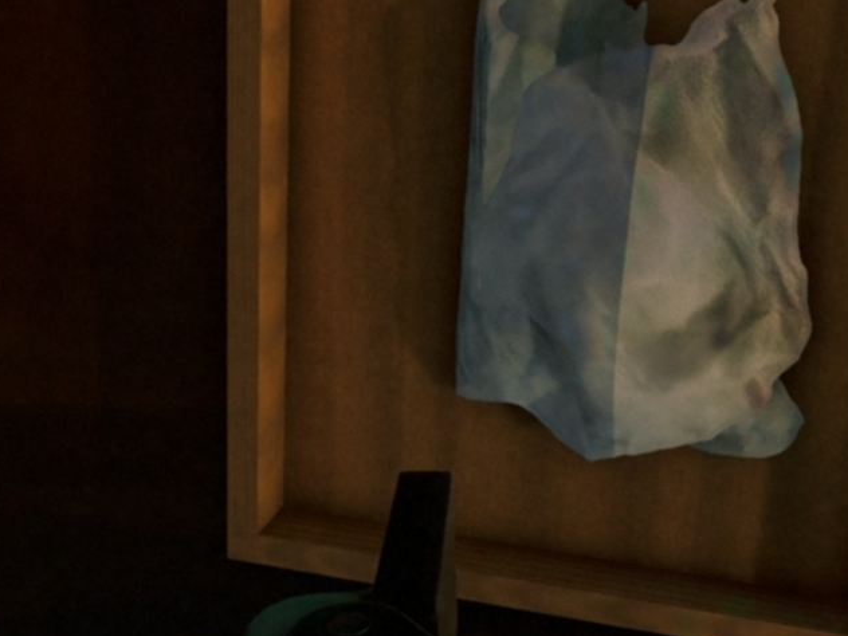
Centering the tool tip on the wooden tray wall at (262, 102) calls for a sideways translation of 8.9 centimetres left.
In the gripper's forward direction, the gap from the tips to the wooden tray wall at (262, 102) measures 13.5 centimetres.
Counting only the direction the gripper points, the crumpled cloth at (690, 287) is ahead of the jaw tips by 11.4 centimetres.
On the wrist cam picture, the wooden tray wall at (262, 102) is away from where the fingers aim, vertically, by 3.4 centimetres up.
